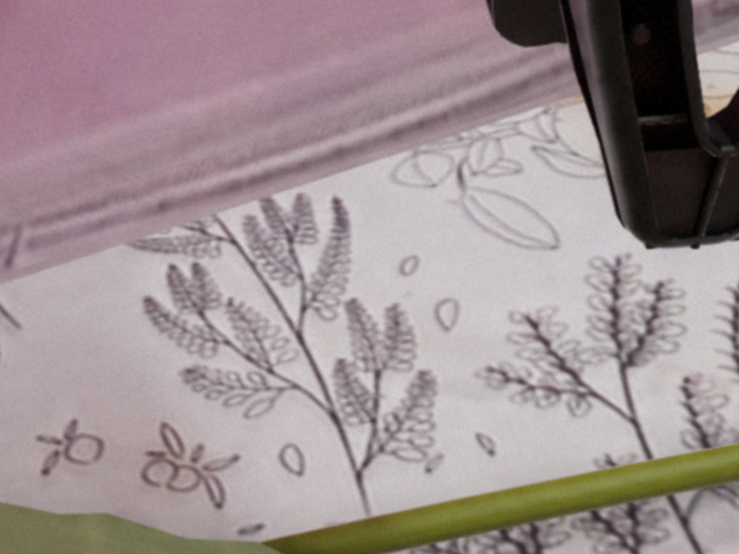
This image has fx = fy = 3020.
<question>Estimate the distance between the camera and the spot at pixel (x=191, y=255). In cm, please. Roughly is fine. Just the number.</question>
<answer>46</answer>
<question>What's the camera depth reading for the spot at pixel (x=467, y=547)? In cm, please. Roughly is fine. Just the number.</question>
<answer>41</answer>
<question>dist the spot at pixel (x=380, y=395) to the spot at pixel (x=308, y=192)? In cm, please. Roughly is fine. Just the number.</question>
<answer>5</answer>
<question>From the viewpoint of this shot, is the spot at pixel (x=600, y=279) under 60 cm away? Yes or no?</question>
<answer>yes</answer>
<question>Hey, which is nearer the camera, the spot at pixel (x=380, y=395) or the spot at pixel (x=41, y=549)?</question>
<answer>spot at pixel (x=41, y=549)</answer>
<question>I'd like to know the distance between the spot at pixel (x=191, y=255) and the spot at pixel (x=600, y=279). In cm, please. Roughly is fine. Just the number.</question>
<answer>6</answer>
<question>If I'm looking through this camera, how far away is the spot at pixel (x=137, y=450)? In cm, please. Roughly is fine. Just the number.</question>
<answer>43</answer>
